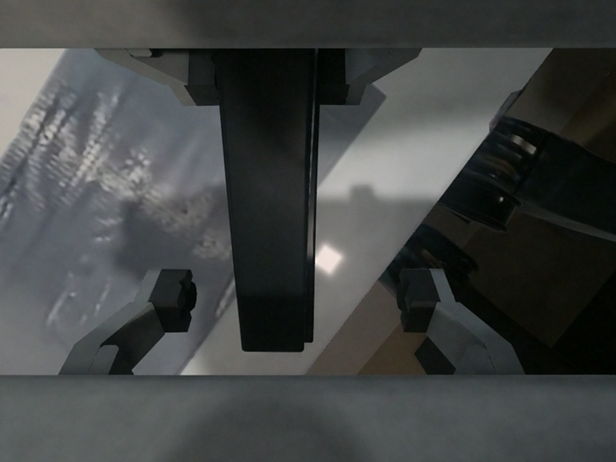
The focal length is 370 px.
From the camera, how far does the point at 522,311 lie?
3.406ft

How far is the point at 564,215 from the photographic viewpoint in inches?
17.81

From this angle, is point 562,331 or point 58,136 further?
point 562,331

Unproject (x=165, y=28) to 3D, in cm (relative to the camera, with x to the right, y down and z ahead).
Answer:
(-2.8, -4.0, 7.5)

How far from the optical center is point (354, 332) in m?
1.045

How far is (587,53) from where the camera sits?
947 millimetres

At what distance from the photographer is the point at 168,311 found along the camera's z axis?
0.418ft

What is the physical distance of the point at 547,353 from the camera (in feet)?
1.515

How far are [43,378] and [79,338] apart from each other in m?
0.201

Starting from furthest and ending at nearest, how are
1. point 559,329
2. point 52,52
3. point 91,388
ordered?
point 559,329
point 52,52
point 91,388

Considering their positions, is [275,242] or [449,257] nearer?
[275,242]

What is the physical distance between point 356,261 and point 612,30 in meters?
0.197

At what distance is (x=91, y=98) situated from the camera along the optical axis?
24.5cm

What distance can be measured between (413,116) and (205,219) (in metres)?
0.156

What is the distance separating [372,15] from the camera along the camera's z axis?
0.234ft

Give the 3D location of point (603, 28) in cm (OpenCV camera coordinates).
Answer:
(5.9, -4.1, 7.5)

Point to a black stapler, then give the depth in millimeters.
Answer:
[255,120], 115 millimeters

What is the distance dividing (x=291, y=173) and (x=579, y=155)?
458 mm
